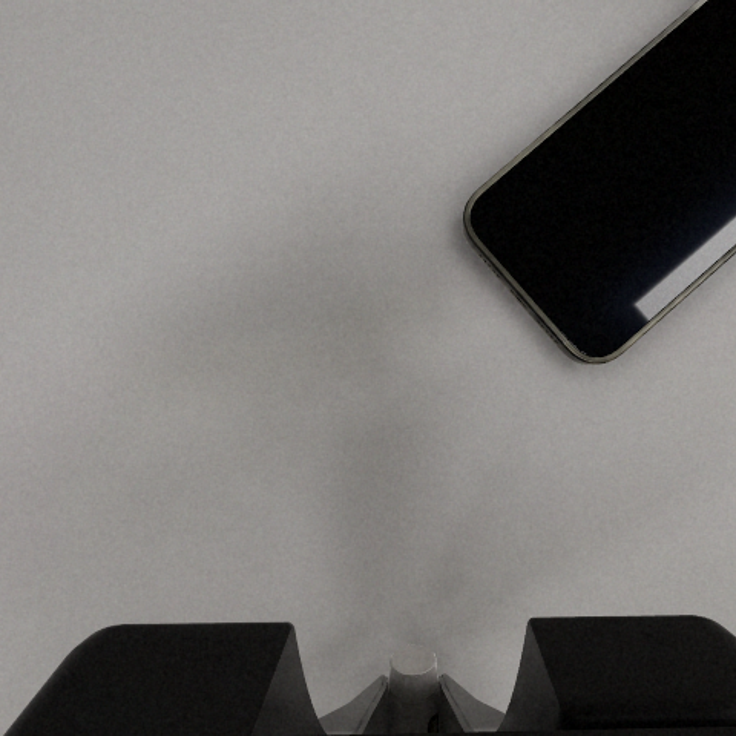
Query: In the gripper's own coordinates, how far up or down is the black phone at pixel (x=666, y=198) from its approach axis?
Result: It's 13.7 centimetres up in the gripper's frame.
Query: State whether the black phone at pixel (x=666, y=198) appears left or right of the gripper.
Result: I'm going with right.
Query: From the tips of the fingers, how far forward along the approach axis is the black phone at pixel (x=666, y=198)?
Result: Approximately 6.5 centimetres.
